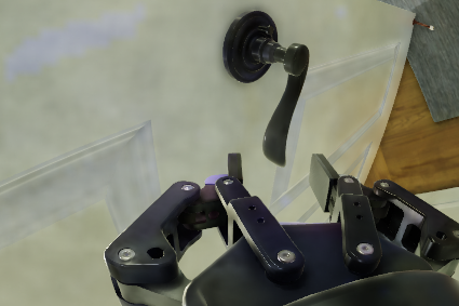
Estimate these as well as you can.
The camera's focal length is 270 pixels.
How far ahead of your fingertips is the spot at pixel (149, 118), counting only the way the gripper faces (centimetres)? 2.2 centimetres.
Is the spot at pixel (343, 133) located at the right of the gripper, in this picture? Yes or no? Yes.
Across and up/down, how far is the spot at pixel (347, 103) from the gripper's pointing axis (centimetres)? 19.0 centimetres right, then 1.9 centimetres down.
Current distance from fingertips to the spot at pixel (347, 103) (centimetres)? 37.0 centimetres.
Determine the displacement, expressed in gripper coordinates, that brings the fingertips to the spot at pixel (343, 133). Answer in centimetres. 20.8 centimetres right, then 9.3 centimetres down, then 35.8 centimetres forward.
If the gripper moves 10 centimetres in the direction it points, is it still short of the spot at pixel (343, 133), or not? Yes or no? Yes.
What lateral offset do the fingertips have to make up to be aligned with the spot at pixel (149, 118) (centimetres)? 8.6 centimetres left.
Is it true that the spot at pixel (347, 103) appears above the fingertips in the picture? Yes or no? Yes.
